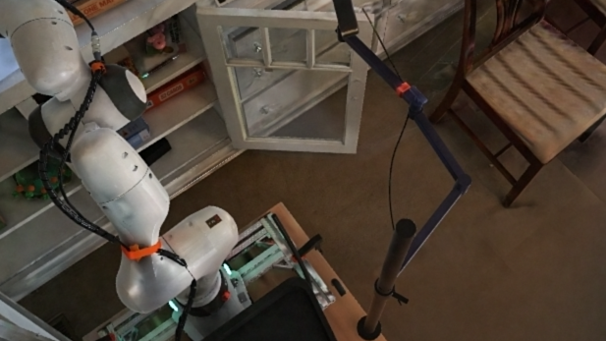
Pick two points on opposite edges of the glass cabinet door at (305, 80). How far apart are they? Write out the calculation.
Physical span ≈ 49.3 cm
Opposite edges: (214, 77), (365, 83)
Span in the image = sqrt((365 - 214)^2 + (83 - 77)^2) = 151 px
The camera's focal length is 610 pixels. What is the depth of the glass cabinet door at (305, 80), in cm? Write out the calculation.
Depth = focal length * physical span / span in the image = 610 * 49.3 / 151 = 199.2 cm
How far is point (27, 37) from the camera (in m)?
1.043
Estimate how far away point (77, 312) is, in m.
2.307
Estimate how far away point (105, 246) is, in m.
2.418
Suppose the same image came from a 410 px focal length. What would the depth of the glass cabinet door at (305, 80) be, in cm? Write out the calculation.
Depth = focal length * physical span / span in the image = 410 * 49.3 / 151 = 133.9 cm
